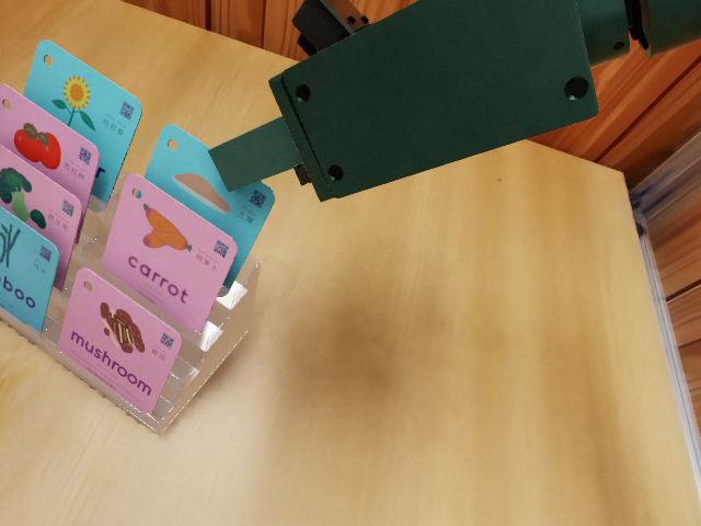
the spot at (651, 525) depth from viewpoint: 14.2 inches
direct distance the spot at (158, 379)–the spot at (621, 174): 23.7 inches
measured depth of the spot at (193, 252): 10.5 inches
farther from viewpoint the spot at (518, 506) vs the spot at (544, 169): the spot at (544, 169)
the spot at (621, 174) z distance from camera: 23.5 inches
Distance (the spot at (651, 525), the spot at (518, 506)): 4.6 inches
